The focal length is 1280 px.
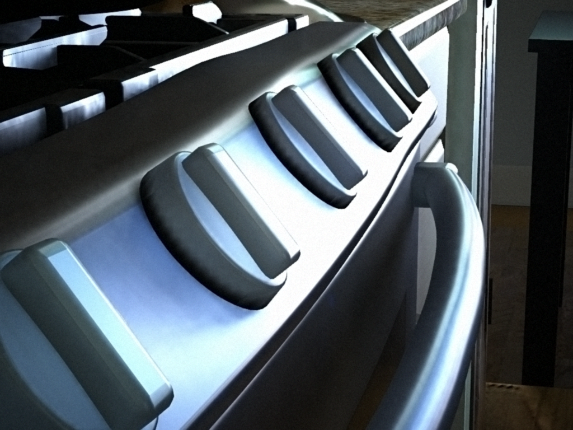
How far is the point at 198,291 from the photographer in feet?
1.257

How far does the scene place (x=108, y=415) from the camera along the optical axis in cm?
27.9

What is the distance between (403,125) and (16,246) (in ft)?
1.113

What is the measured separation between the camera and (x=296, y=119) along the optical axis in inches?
20.53

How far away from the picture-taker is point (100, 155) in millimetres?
429

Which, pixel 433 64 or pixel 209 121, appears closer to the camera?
pixel 209 121

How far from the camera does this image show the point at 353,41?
2.561ft

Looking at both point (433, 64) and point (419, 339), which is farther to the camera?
point (433, 64)

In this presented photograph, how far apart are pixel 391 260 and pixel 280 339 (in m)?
0.316

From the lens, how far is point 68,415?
27.0cm

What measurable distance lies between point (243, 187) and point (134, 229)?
0.042 m

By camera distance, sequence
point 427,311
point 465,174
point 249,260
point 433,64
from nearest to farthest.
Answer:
1. point 249,260
2. point 427,311
3. point 433,64
4. point 465,174

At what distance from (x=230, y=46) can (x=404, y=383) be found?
31.8 centimetres

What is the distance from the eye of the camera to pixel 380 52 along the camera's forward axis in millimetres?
750

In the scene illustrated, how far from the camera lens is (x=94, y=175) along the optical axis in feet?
1.307

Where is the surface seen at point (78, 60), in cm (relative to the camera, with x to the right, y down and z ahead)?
(-10.1, -7.5, 62.0)

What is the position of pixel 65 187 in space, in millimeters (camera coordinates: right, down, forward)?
(-66, -8, 382)
